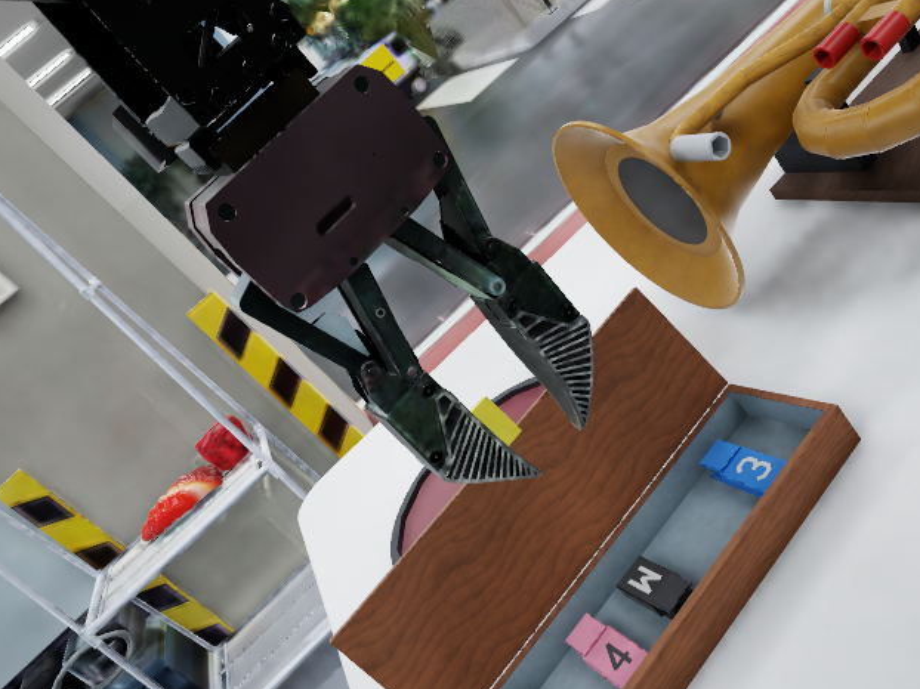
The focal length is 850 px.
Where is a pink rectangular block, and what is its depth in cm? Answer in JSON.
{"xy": [613, 661], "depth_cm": 39.2}
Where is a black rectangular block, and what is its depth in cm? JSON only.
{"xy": [672, 592], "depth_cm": 39.5}
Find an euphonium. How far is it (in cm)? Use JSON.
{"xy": [669, 182], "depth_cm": 52.9}
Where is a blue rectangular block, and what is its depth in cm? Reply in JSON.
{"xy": [737, 470], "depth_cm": 43.1}
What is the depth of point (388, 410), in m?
0.31
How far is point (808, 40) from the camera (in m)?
0.49
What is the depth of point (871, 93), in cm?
65.1
